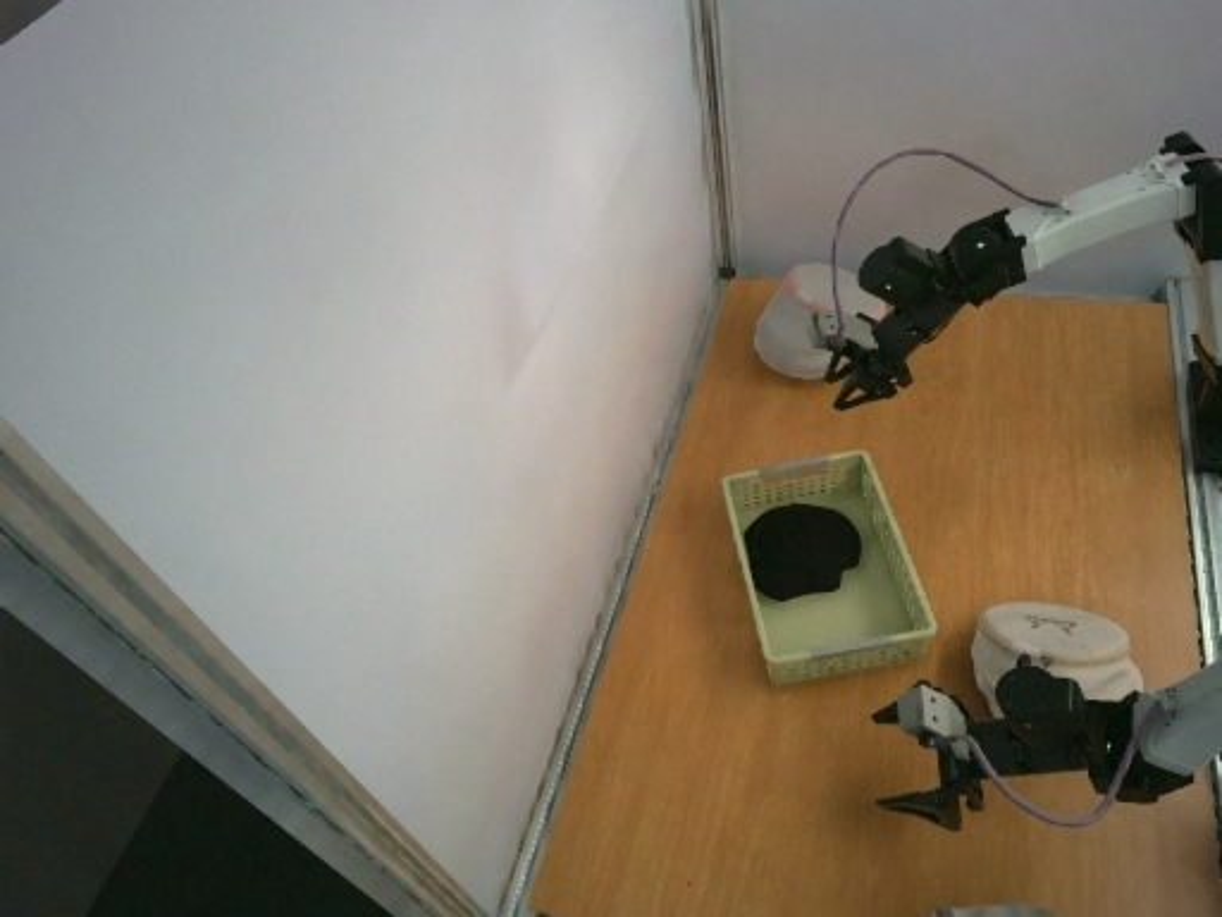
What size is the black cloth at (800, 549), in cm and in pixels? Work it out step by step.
True span ~ 15.5 cm
Opposite edges: (749, 560), (861, 537)
Span in the image = sqrt((861 - 749)**2 + (560 - 537)**2) = 114 px
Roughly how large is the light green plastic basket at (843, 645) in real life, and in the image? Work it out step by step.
True span ~ 29.5 cm
Opposite edges: (804, 458), (857, 670)
Span in the image = sqrt((857 - 804)**2 + (670 - 458)**2) = 219 px
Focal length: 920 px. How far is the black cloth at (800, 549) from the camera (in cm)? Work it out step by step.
Distance = focal length * true span / span in the image = 920 * 15.5 / 114 = 125.1 cm
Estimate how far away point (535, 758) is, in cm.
113.1
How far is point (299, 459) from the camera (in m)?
0.628
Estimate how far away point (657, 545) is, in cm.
133.4
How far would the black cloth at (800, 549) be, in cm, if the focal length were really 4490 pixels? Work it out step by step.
Distance = focal length * true span / span in the image = 4490 * 15.5 / 114 = 610.5 cm
